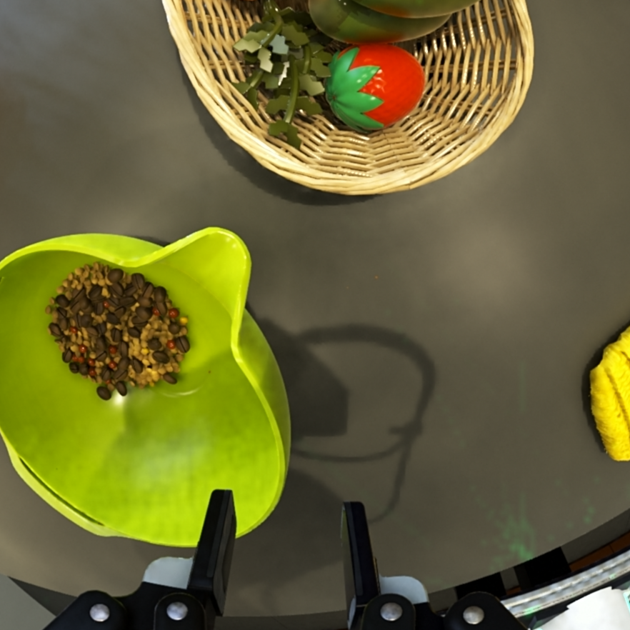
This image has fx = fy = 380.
In this wrist-cam shot, is the wicker basket at x=392, y=159 on the left or the right side of the fingers?
Right
Which way must you shift to be aligned with the red fruit at x=383, y=93: left or right?
Right
how far forward must the claw go to be level with the wicker basket at x=392, y=159
A rough figure will do. Spell it out.
Nine centimetres
Please identify which of pixel x=223, y=263 and pixel x=161, y=390 is closest to the gripper fingertips.
Pixel x=223, y=263
In the gripper's camera frame: up or down to point at the red fruit at x=383, y=93?
Up
in gripper frame, up/down to the wicker basket at x=392, y=159? A rough figure will do. Spell it out.
Eleven centimetres up
